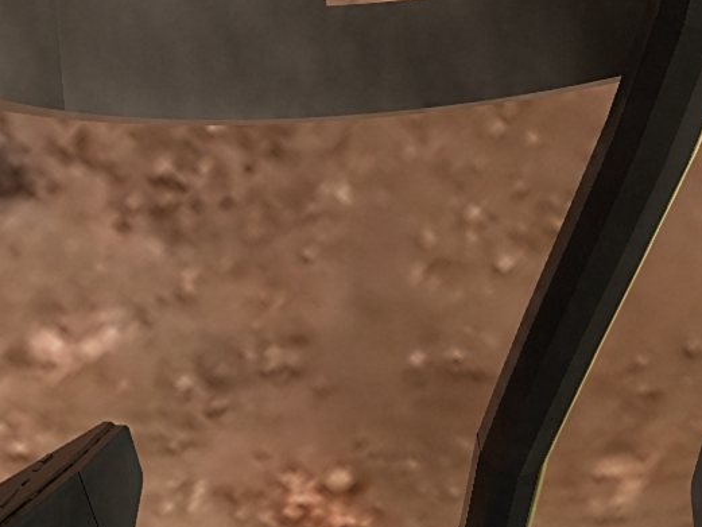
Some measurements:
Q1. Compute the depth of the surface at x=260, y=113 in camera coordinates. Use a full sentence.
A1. Seen from the camera, the surface at x=260, y=113 lies at a depth of 10.5 cm.

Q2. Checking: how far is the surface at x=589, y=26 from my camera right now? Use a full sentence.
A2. From where the picture was taken, the surface at x=589, y=26 is about 10.2 cm away.

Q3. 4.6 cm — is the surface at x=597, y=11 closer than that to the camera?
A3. No.

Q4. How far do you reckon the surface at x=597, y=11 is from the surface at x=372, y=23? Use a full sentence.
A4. Taking depth into account, the surface at x=597, y=11 and the surface at x=372, y=23 are 1.9 cm apart.

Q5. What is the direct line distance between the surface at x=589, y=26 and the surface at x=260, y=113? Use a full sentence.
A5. The estimated distance from the surface at x=260, y=113 to the surface at x=589, y=26 is 2.7 cm.

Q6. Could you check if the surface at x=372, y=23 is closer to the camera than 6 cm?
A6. No.

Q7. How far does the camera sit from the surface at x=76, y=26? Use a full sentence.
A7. In camera coordinates, the surface at x=76, y=26 has a depth of 9.7 cm.

